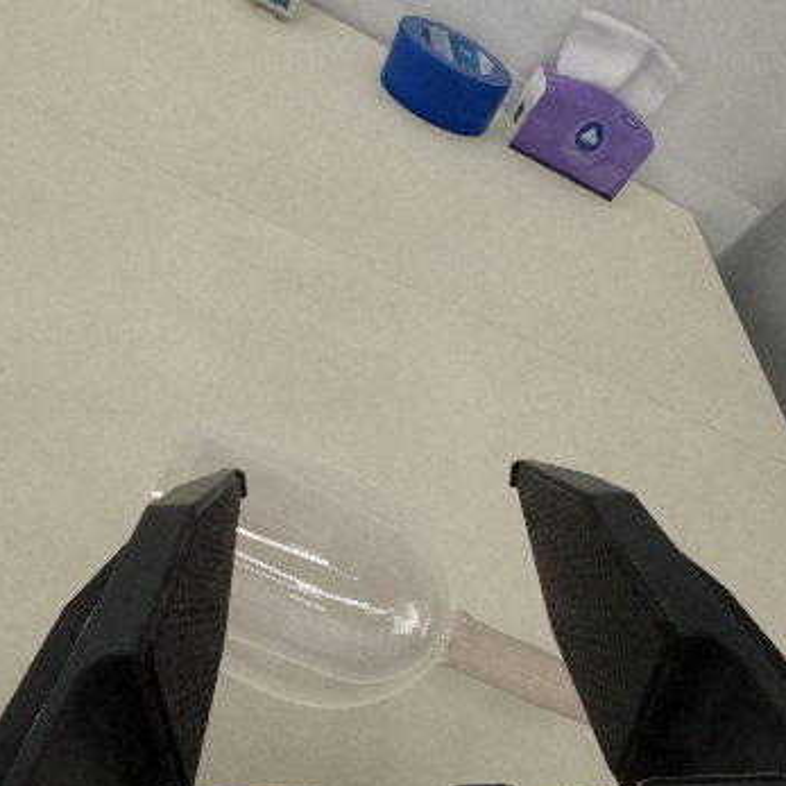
**Please work out how wide the purple tissue pack is. Use meters. Return JSON.**
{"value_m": 0.132}

